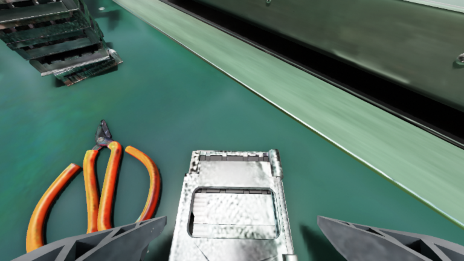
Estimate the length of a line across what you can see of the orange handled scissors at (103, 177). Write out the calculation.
Physical span ≈ 2.6 cm
Edges: (84, 174), (116, 179)
Apparent span = sqrt((116 - 84)^2 + (179 - 174)^2) = 32 px
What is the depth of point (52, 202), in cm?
11.7
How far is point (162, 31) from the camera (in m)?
0.290
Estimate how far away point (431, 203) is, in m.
0.120
